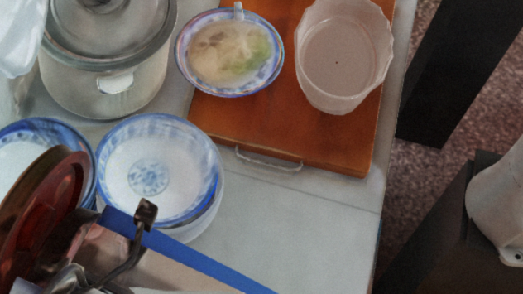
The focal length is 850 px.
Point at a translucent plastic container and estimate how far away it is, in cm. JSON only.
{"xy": [346, 16], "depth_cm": 146.5}
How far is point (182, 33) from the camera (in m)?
1.40
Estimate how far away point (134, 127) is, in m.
1.27
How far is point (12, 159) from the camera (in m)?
1.25
